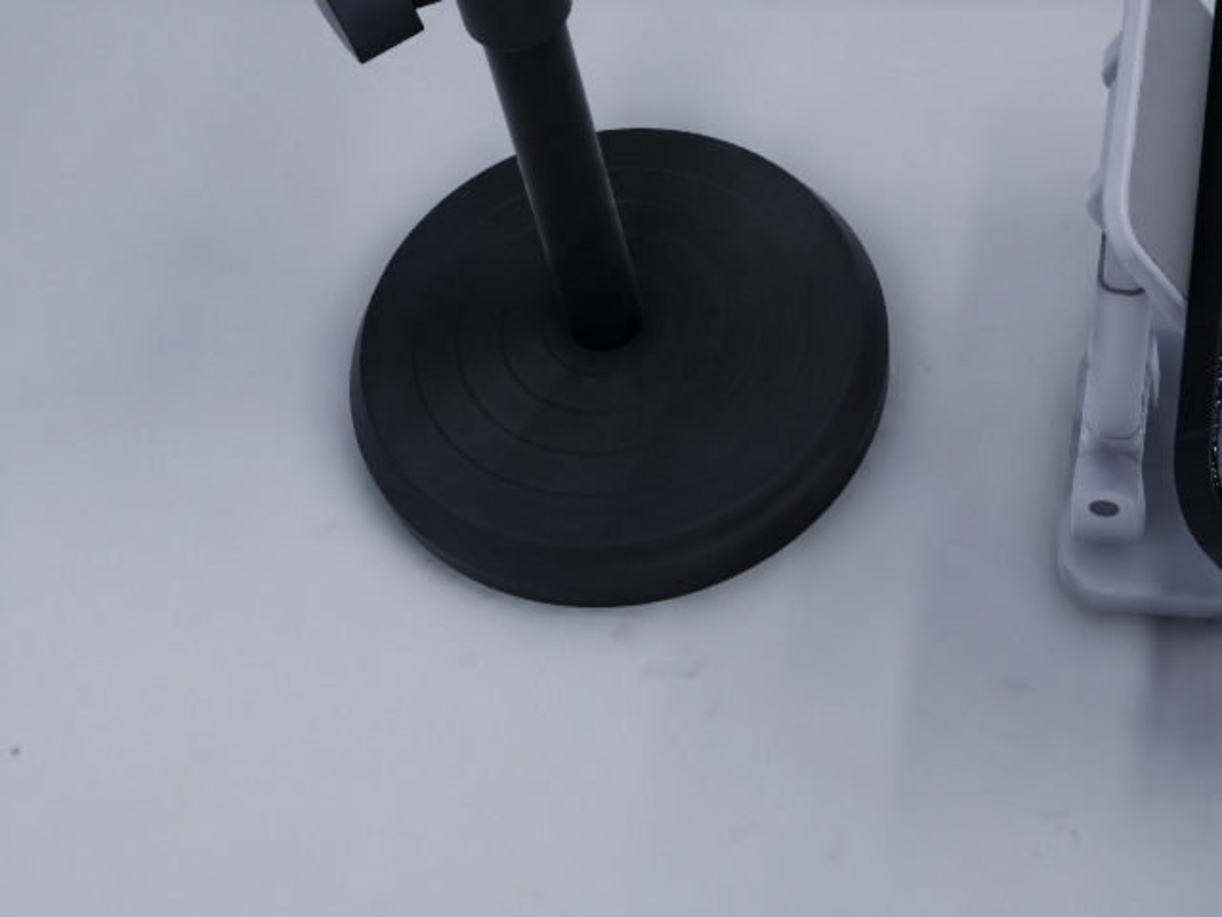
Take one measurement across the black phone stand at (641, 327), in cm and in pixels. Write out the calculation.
True span ≈ 11.2 cm
Edge pixels: (395, 254), (885, 401)
Apparent span = √((885 - 395)² + (401 - 254)²) = 512 px
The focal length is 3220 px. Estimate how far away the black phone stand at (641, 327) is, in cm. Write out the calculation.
Depth = focal length × true span / apparent span = 3220 × 11.2 / 512 = 70.4 cm
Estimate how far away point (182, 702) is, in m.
0.662
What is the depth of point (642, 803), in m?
0.632
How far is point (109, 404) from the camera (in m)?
0.706
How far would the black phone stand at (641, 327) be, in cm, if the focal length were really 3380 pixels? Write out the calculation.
Depth = focal length × true span / apparent span = 3380 × 11.2 / 512 = 73.9 cm
